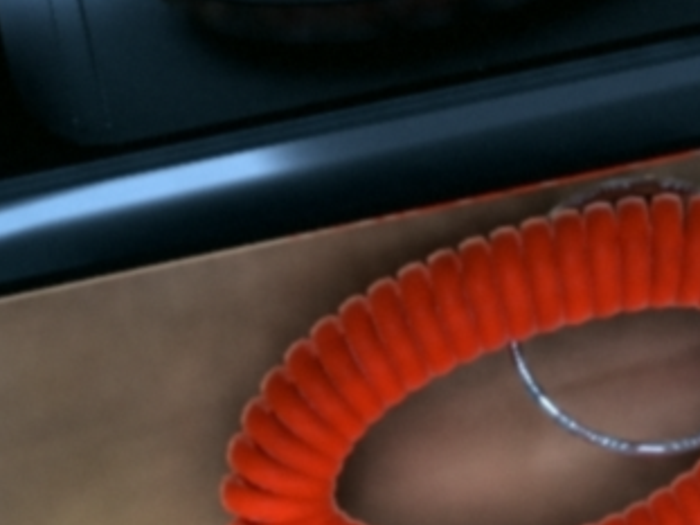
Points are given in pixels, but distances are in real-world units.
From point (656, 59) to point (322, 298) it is 69 millimetres.
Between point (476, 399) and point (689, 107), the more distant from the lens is point (476, 399).
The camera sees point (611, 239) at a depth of 133 millimetres.
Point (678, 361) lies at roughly 143 millimetres from the camera.
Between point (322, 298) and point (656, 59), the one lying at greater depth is point (322, 298).
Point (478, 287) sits 134 millimetres from the camera.
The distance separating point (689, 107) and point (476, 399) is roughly 68 millimetres.
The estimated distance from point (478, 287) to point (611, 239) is 13 millimetres.
